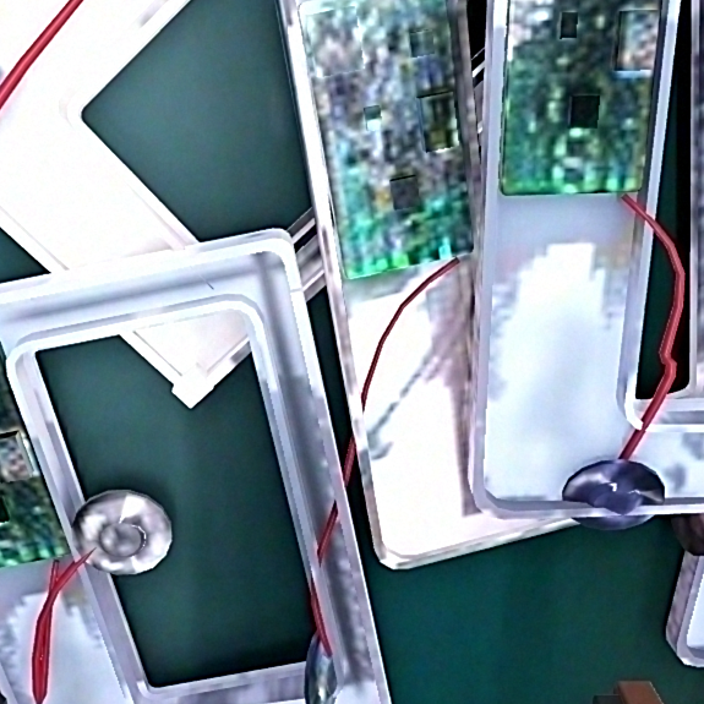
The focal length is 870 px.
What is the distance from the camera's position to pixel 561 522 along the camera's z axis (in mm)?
145

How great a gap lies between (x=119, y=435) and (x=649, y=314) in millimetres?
87

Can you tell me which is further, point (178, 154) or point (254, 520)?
point (254, 520)

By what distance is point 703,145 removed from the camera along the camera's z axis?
0.13 m

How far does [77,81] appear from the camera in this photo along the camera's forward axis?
111mm

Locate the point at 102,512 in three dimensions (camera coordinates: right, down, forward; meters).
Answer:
(-0.038, 0.024, 0.129)

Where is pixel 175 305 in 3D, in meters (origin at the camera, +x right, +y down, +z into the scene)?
(-0.025, -0.007, 0.121)

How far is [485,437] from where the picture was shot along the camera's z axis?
0.13 meters

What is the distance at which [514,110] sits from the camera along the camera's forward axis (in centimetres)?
11.2

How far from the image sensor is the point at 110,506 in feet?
0.42

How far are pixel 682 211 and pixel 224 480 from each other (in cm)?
8.4

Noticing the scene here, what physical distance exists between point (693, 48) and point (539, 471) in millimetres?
64

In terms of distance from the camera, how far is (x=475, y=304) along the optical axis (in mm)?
125

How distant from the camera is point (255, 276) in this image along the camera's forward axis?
12.1 cm

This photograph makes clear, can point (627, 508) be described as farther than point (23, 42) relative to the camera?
Yes

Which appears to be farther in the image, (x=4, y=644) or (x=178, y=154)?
(x=4, y=644)

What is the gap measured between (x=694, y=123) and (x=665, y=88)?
1.7 cm

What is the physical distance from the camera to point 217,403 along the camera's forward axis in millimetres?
136

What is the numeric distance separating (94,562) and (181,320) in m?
0.04

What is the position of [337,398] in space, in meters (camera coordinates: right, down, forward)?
(-0.002, 0.007, 0.139)

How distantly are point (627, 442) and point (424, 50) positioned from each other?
0.06 metres
